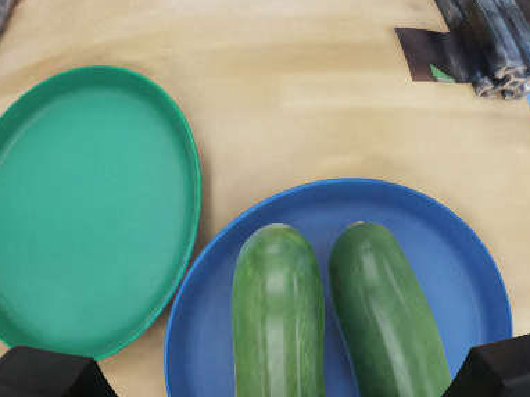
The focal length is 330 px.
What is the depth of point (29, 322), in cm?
17.0
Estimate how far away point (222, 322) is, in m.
0.168
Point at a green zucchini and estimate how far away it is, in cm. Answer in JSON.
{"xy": [366, 268], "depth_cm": 13.3}
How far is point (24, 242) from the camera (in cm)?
18.0
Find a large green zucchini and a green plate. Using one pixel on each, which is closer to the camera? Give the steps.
Large green zucchini: pixel (269, 308), depth ≈ 12.7 cm
Green plate: pixel (107, 236), depth ≈ 17.8 cm
Depths: 12.7 < 17.8
Closer to the camera: large green zucchini
